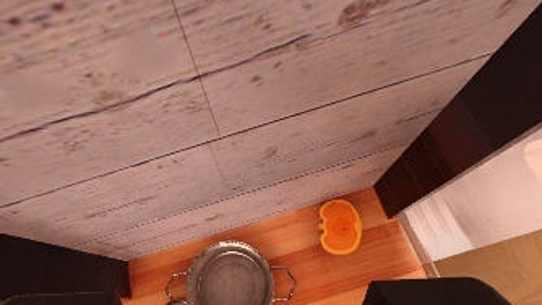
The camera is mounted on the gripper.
width across the orange toy pumpkin:
1.9 inches
Euclidean the orange toy pumpkin seen at <341, 213>–the silver metal container seen at <239, 278>:
5.7 inches
the silver metal container observed depth:
14.4 inches
